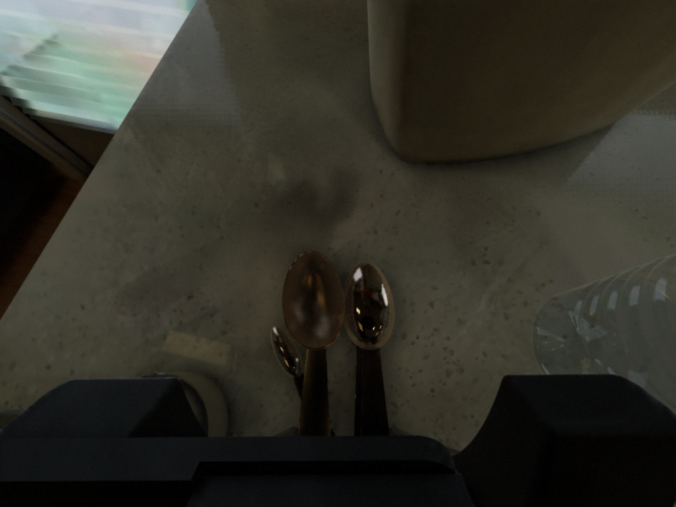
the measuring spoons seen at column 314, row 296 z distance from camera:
6.6 inches.
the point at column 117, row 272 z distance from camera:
7.8 inches.
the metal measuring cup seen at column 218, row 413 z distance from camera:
6.0 inches.
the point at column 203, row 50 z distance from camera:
10.7 inches.
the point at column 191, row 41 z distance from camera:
10.9 inches.
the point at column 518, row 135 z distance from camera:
7.6 inches.
